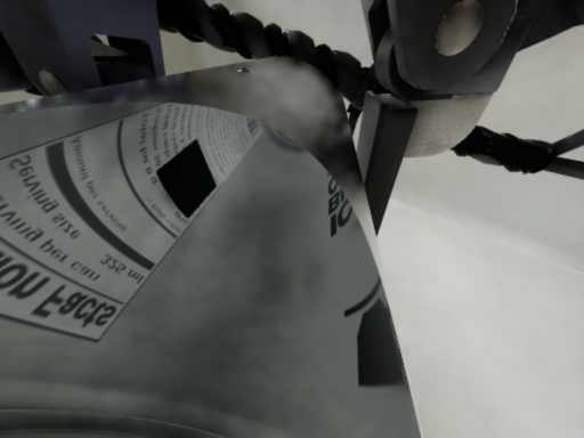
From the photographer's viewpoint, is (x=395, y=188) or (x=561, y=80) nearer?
(x=561, y=80)

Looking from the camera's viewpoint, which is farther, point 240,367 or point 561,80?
point 561,80

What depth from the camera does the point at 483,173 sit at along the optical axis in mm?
150

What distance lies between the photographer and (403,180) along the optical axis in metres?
0.190

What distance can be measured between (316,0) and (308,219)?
183mm

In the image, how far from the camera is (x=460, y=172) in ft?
0.519

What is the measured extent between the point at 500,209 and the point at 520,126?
0.242 ft

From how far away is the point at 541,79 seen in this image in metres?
0.107

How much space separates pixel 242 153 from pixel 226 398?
100 millimetres

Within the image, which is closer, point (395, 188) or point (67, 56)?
point (67, 56)

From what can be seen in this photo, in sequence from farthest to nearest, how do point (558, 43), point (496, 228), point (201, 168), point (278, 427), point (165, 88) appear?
point (496, 228), point (558, 43), point (201, 168), point (278, 427), point (165, 88)

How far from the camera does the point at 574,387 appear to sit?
0.107 meters

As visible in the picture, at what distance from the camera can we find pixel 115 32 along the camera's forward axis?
3.7cm

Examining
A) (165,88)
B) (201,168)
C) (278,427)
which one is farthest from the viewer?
(201,168)

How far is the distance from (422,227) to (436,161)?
65 mm

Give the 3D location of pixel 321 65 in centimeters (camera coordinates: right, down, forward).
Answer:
(1.0, -5.3, 6.0)

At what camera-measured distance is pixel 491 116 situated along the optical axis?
12.7 centimetres

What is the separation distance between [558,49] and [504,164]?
11.7 cm

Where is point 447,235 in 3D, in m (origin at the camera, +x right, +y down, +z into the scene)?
(0.157, 0.017, 0.175)

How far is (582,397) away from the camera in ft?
0.341

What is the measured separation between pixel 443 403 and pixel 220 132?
0.194m

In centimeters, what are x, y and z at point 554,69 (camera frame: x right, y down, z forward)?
(15.4, -8.8, 10.2)

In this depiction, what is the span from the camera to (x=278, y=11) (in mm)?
155
